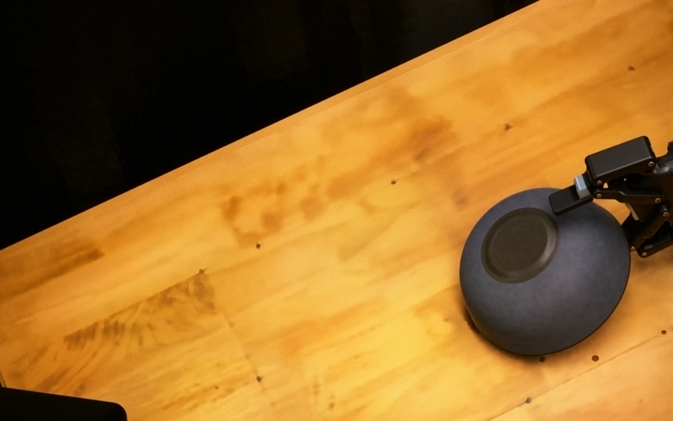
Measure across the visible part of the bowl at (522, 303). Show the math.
True size: about 15.7 cm
Opposite edges: (465, 242), (618, 304)
Apparent size = sqrt((618 - 465)^2 + (304 - 242)^2) = 165 px
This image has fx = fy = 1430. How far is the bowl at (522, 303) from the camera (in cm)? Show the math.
Depth = focal length * true size / apparent size = 1430 * 15.7 / 165 = 136.1 cm
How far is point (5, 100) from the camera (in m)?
1.513
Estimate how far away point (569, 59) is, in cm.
159.3
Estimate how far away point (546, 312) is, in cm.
130.4
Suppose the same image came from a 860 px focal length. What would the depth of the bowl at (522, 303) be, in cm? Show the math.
Depth = focal length * true size / apparent size = 860 * 15.7 / 165 = 81.8 cm
